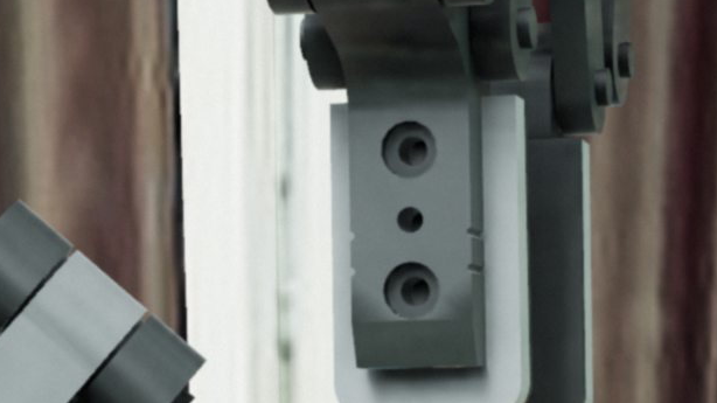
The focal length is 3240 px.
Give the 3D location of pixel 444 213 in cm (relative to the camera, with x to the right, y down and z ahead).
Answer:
(1.0, 0.1, 36.5)

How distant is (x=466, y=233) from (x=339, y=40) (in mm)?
26

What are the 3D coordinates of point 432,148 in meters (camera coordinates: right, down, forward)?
(0.008, -0.006, 0.368)

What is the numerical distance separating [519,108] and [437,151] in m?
0.013

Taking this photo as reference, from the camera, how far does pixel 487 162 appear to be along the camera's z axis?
37.2 centimetres

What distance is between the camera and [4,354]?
30.7 centimetres

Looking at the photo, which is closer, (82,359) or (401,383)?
(82,359)

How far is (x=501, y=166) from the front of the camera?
371 mm

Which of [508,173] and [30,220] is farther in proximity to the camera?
[508,173]

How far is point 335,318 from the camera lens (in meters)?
0.375

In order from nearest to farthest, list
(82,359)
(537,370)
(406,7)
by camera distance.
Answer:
(82,359), (406,7), (537,370)

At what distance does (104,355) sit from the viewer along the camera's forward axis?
1.013ft

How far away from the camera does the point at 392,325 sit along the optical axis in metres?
0.366

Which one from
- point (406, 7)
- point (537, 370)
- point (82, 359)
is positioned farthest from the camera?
point (537, 370)

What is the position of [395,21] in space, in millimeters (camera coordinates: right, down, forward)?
(4, -20, 358)

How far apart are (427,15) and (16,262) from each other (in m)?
0.067

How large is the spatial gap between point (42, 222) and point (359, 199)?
0.206 ft

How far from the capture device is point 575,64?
0.413m

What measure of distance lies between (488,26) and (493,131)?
13 millimetres

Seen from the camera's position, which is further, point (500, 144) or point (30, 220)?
point (500, 144)

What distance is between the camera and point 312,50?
37.1 cm

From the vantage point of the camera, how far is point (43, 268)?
1.015 feet
